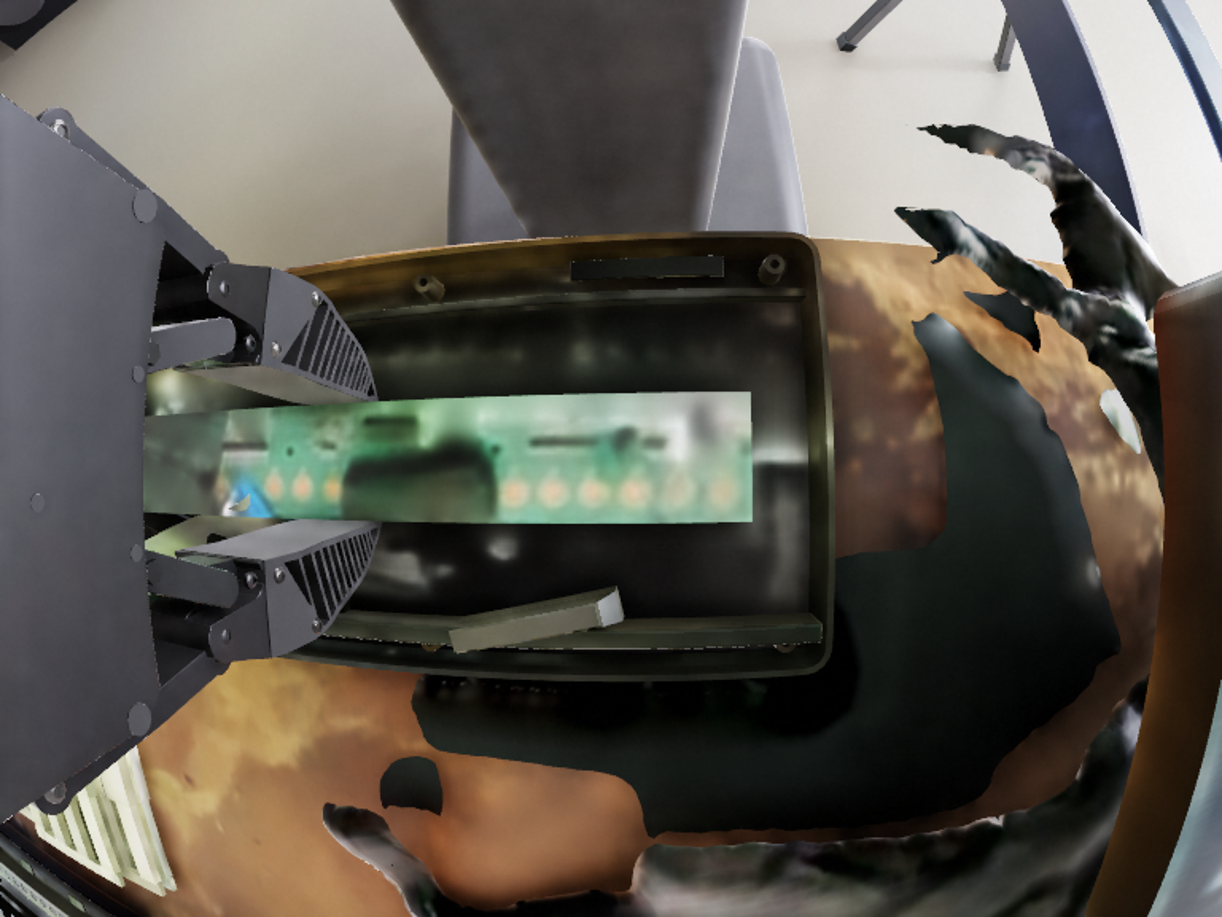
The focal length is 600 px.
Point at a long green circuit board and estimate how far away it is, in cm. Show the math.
Location: (638, 476)
Endpoints: (443, 398), (451, 521)
Size in pixels = √((451 − 443)² + (521 − 398)²) = 123 px
Real size ≈ 3.5 cm
Distance from the camera = focal length × real size ÷ size in pixels = 600 × 3.5 ÷ 123 = 17.1 cm
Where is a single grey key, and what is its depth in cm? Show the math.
Location: (592, 608)
Endpoints: (450, 638), (620, 604)
Size in pixels = √((620 − 450)² + (638 − 604)²) = 173 px
Real size ≈ 5.1 cm
Distance from the camera = focal length × real size ÷ size in pixels = 600 × 5.1 ÷ 173 = 17.7 cm
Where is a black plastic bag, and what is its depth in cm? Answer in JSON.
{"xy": [891, 675], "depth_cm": 17.3}
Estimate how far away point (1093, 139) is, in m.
0.52
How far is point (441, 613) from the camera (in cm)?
18.2
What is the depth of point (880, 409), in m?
0.18
